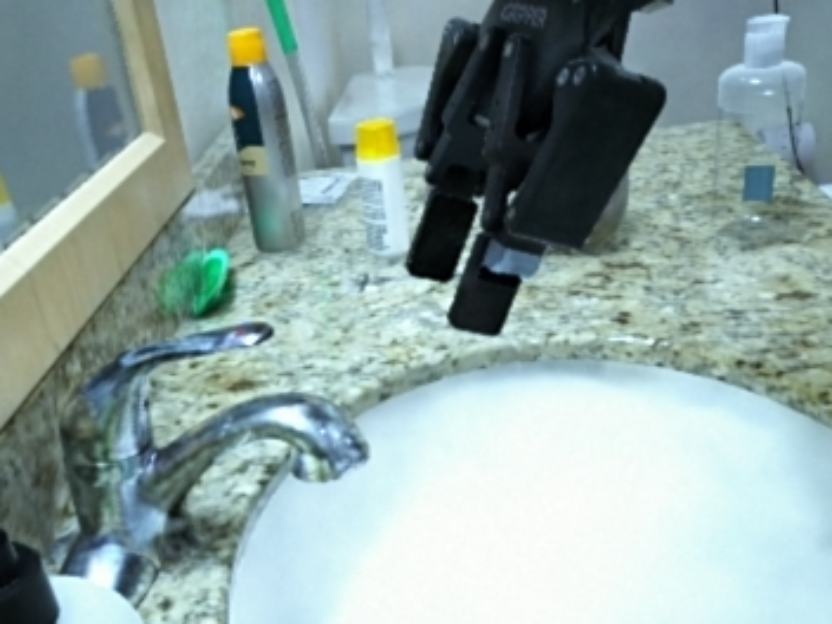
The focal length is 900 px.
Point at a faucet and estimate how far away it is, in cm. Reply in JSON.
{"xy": [109, 440], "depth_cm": 43.2}
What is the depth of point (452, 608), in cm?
61.7
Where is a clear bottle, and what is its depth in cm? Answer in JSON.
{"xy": [755, 204], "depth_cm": 68.7}
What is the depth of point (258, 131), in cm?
80.4
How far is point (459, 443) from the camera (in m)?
0.665
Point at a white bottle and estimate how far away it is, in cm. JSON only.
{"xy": [377, 190], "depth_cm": 77.3}
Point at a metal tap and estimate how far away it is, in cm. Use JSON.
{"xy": [147, 542], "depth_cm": 46.0}
